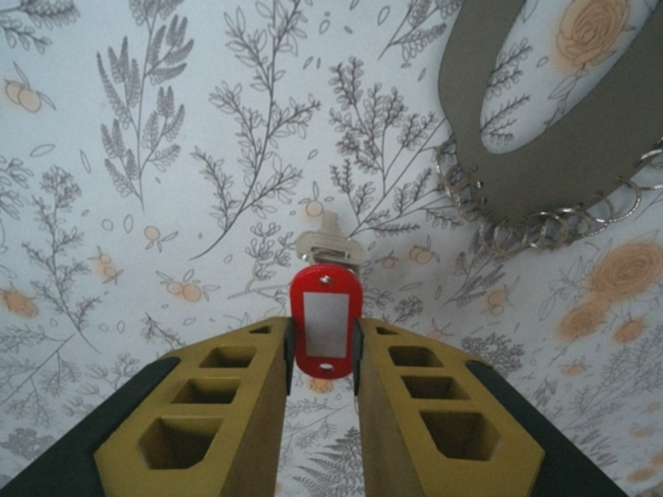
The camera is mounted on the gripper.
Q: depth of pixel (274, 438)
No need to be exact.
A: 7 cm
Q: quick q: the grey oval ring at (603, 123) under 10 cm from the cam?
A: Nope
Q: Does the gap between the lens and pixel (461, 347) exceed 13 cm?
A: Yep
